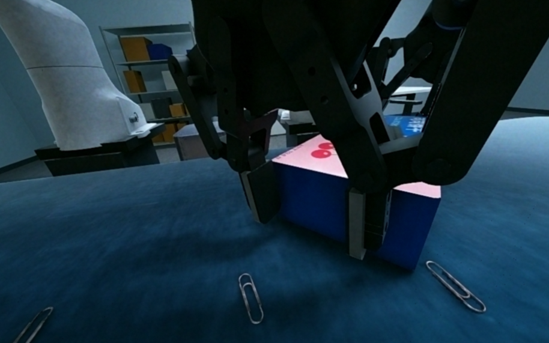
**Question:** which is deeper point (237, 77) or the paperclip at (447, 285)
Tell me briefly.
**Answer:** the paperclip at (447, 285)

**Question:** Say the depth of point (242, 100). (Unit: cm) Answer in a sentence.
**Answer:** I'd estimate 8.4 cm.

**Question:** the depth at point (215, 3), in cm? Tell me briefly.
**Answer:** Roughly 7.4 cm.

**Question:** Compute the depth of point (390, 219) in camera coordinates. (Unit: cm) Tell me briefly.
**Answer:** Close to 10.3 cm.

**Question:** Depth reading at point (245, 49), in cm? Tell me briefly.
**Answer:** 7.4 cm.

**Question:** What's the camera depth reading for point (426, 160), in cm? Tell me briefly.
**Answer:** Depth: 5.5 cm.

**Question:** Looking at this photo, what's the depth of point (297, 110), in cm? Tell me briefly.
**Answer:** About 7.4 cm.

